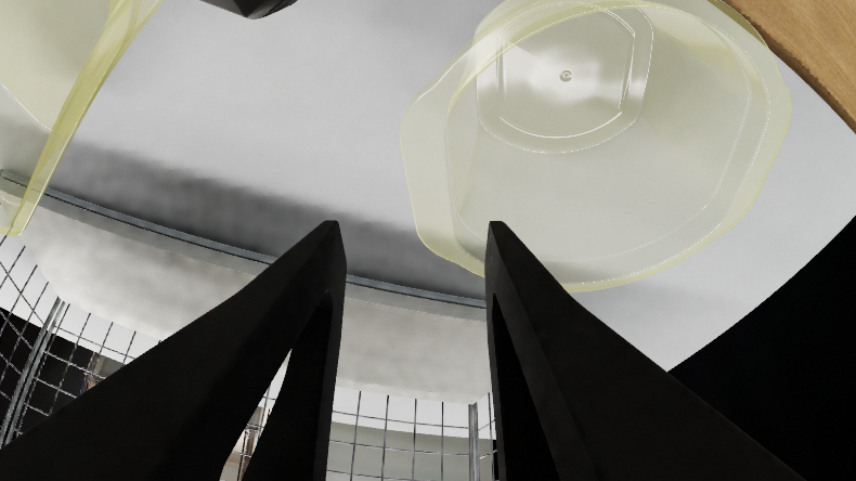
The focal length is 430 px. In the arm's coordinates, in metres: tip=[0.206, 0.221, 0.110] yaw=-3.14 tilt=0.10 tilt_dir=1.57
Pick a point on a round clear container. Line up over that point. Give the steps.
Round clear container: pixel (630, 210)
Where the gripper would land: (417, 180)
Error right in the image: about 0.075 m
Error up in the image: about -0.034 m
Image right, in the arm's axes = (cos(yaw), sin(yaw)) = (cos(-3.14), sin(-3.14)) = (-1.000, -0.002)
Image up, in the arm's axes = (-sin(yaw), cos(yaw)) = (0.002, -1.000)
Move = error right * image right + error up * image up = 0.075 * (-1.000, -0.002) + (-0.034) * (0.002, -1.000) = (-0.075, 0.034) m
New position = tip + move = (0.206, 0.221) + (-0.075, 0.034) = (0.131, 0.255) m
Length of the move = sqrt((-0.075)^2 + 0.034^2) = 0.082 m
Lined up before moving (within 0.02 m)? 0.082 >= 0.02, so no
